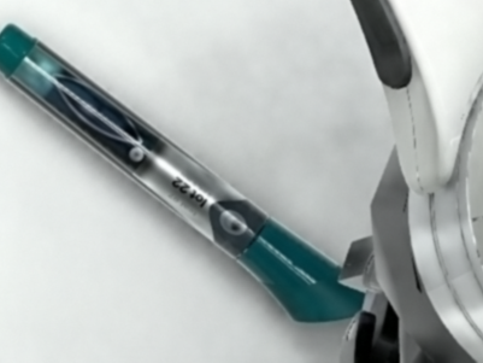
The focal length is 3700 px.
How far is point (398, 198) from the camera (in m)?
0.84
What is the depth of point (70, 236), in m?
1.09
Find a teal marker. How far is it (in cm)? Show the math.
Location: (99, 128)
Opposite edges: (107, 160), (141, 117)
Size in the image = sqrt((141 - 107)^2 + (160 - 117)^2) = 55 px
True size ≈ 1.6 cm
Depth = focal length * true size / size in the image = 3700 * 1.6 / 55 = 107.6 cm
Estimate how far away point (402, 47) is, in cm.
78.4
